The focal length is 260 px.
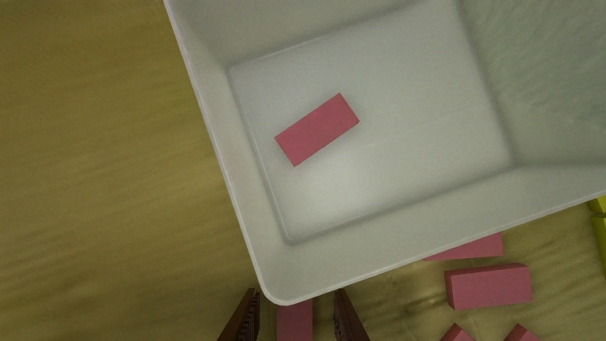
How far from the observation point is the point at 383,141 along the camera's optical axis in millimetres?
154

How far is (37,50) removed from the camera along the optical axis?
15.7 cm

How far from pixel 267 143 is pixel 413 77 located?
9.5 cm

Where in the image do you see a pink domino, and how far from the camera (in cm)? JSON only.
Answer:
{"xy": [329, 114], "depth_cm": 14.7}

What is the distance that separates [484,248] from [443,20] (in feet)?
0.444

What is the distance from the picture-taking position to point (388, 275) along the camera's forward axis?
15.6cm

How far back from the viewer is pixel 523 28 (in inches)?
4.91

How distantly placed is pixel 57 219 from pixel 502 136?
0.884 feet

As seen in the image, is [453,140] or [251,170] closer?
[251,170]

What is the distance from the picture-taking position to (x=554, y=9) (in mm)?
110

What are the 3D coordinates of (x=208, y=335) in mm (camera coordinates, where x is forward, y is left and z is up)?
(155, 56, -98)

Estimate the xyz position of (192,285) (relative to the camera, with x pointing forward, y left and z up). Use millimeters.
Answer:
(155, 66, -68)

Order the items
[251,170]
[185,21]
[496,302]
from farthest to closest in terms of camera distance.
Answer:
[496,302]
[251,170]
[185,21]

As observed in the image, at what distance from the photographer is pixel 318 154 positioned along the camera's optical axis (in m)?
0.154

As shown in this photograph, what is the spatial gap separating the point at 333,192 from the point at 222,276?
0.083 meters

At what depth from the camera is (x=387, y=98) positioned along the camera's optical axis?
0.507 feet

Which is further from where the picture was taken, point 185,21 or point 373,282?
point 373,282

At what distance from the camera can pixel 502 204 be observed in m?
0.103
